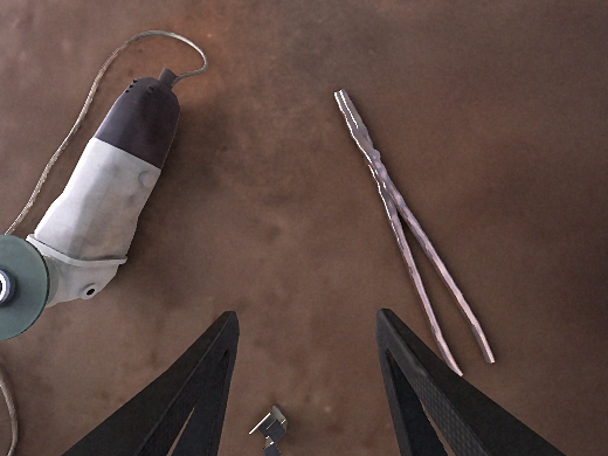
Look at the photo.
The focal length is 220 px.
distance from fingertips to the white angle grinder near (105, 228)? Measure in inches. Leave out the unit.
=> 9.7
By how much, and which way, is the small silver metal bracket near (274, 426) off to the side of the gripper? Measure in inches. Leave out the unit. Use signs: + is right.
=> -1.2
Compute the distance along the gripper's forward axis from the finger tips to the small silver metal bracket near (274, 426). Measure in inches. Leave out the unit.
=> 1.1
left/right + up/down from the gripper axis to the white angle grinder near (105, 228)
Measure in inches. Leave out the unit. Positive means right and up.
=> [-8.1, -1.2]
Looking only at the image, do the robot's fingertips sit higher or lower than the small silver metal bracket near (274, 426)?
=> higher
